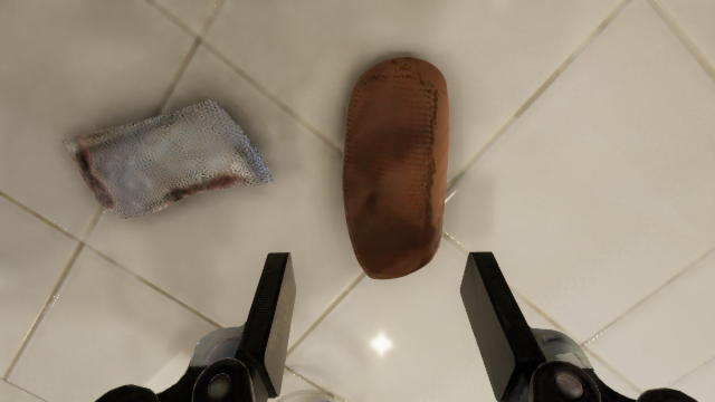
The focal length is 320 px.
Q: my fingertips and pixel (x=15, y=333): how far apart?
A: 20.3 cm.
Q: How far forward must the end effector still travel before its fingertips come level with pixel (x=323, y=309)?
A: 1.6 cm.
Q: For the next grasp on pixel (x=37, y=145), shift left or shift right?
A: Left.
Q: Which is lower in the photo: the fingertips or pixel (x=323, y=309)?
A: Pixel (x=323, y=309).
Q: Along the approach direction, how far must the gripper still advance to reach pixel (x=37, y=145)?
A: 4.2 cm.
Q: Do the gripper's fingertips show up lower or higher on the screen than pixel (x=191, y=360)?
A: Higher.
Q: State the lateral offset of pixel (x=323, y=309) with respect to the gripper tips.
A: 2.5 cm to the left.
